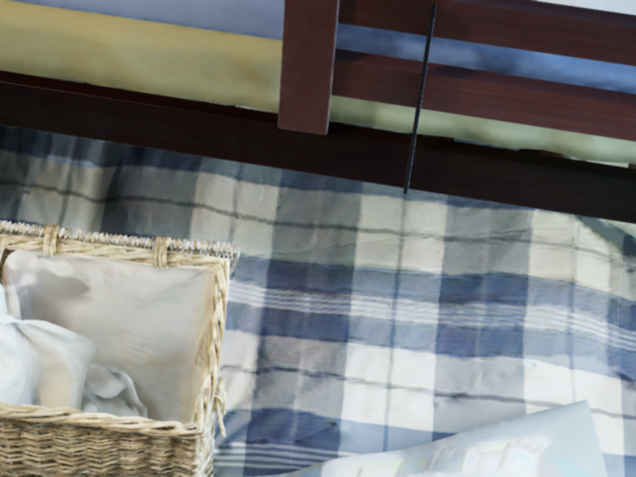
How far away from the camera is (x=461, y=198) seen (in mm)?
3489

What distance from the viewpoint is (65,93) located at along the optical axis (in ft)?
8.490

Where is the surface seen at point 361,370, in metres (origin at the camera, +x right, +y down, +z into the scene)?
(0.076, 0.231, 3.277)

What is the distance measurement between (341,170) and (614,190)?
0.381 metres

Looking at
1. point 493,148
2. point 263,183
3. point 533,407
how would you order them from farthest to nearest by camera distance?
point 263,183, point 533,407, point 493,148

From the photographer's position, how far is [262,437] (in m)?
3.205

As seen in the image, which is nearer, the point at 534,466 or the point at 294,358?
the point at 534,466

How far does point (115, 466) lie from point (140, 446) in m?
0.080

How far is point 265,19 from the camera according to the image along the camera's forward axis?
8.122 ft

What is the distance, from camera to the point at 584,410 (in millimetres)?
3201

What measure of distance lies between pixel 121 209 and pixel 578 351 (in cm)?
86.8

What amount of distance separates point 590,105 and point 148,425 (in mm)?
764

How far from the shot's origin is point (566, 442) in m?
3.117

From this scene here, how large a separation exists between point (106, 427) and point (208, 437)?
0.268m

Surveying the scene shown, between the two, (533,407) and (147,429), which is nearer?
(147,429)

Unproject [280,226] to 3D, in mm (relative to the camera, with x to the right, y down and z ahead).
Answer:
(-69, -23, 3435)

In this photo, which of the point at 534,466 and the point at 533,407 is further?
the point at 533,407

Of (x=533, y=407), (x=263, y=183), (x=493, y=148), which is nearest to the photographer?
(x=493, y=148)

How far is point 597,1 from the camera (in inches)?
96.36

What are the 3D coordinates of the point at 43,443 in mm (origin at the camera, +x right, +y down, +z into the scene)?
(-398, 297, 2698)

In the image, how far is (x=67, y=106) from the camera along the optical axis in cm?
261.2

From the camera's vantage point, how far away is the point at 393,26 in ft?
7.795

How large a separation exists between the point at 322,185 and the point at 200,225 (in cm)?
24.8
